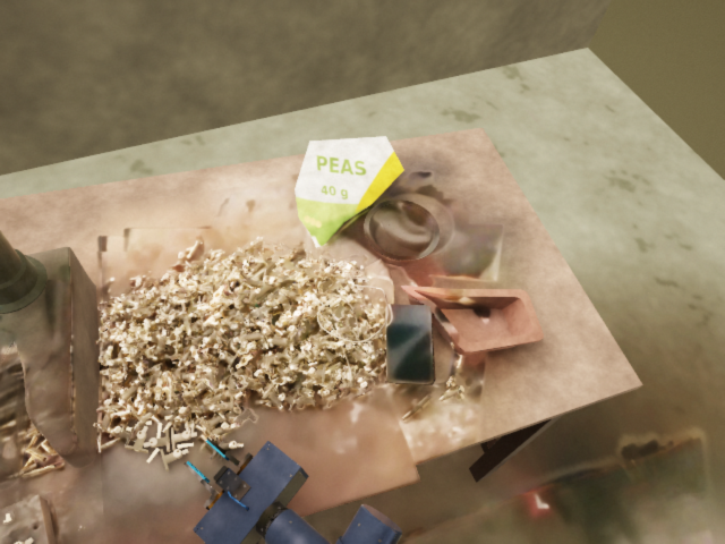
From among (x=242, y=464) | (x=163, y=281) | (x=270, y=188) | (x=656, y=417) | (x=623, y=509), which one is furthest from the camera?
(x=656, y=417)

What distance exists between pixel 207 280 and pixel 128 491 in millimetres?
389

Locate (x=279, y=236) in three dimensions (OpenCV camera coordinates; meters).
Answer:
(-0.182, -0.078, 1.209)

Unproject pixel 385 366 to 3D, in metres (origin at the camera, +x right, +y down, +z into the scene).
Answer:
(0.044, 0.179, 1.044)

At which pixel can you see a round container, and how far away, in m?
(393, 238), 1.234 m

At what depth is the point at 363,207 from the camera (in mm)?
1220

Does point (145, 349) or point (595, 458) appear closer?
point (145, 349)

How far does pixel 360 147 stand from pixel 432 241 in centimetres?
28.6

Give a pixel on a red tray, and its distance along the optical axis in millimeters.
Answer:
(477, 322), 1137 millimeters

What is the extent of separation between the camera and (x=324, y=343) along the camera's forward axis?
1.013 metres

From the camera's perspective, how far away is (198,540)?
34.13 inches

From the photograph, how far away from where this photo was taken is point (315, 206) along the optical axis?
3.966 ft

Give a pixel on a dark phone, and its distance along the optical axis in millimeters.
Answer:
(406, 324), 1049 millimeters

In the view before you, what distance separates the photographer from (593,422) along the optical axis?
197.1 centimetres

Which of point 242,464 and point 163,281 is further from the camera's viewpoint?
point 163,281

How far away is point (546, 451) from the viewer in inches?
74.52

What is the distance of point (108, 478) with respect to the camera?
2.958 feet

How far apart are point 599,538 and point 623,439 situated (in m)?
0.363

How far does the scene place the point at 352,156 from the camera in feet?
4.171

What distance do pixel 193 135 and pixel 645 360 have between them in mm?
2146
